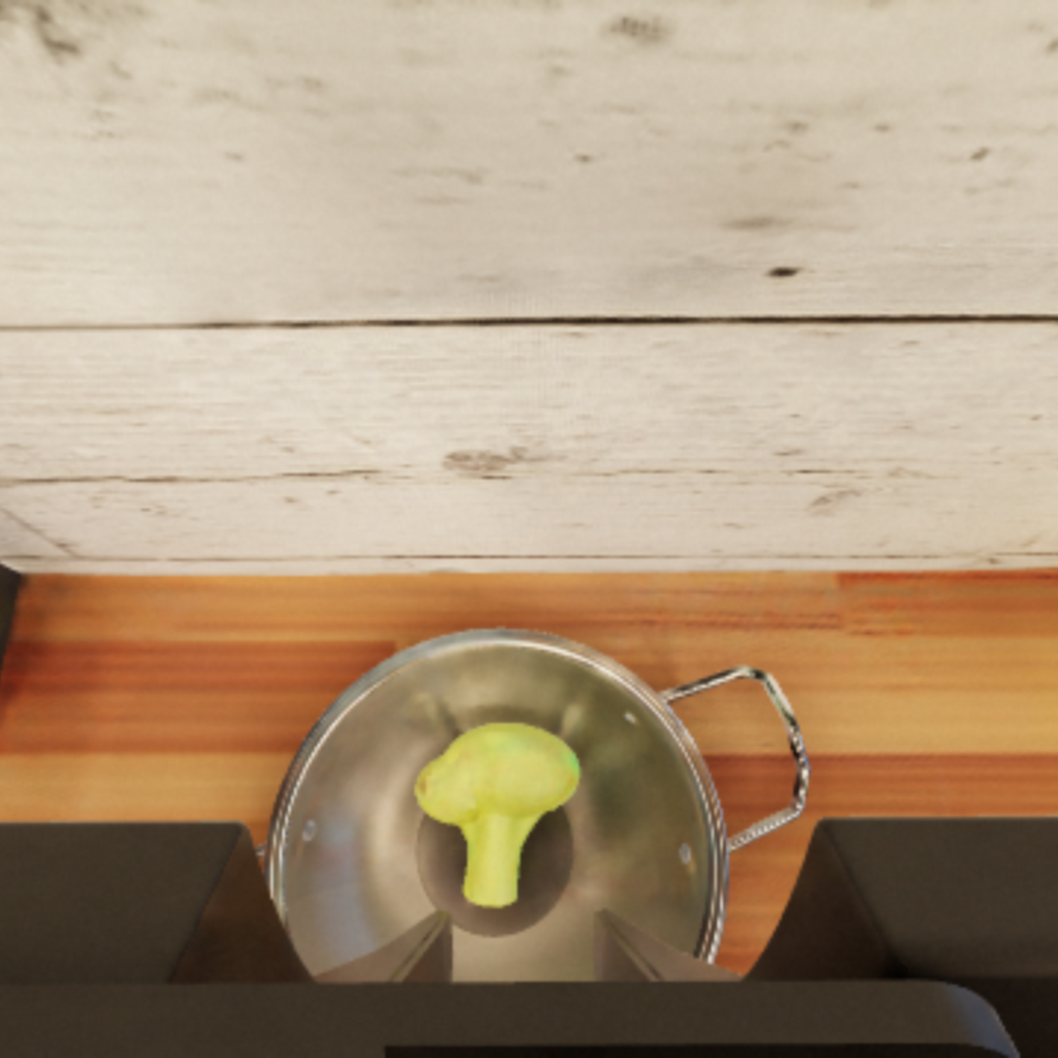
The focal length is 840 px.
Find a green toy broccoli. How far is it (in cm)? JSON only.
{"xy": [521, 768], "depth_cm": 18.3}
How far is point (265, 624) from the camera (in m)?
0.221
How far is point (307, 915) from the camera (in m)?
0.180
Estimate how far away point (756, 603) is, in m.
0.223
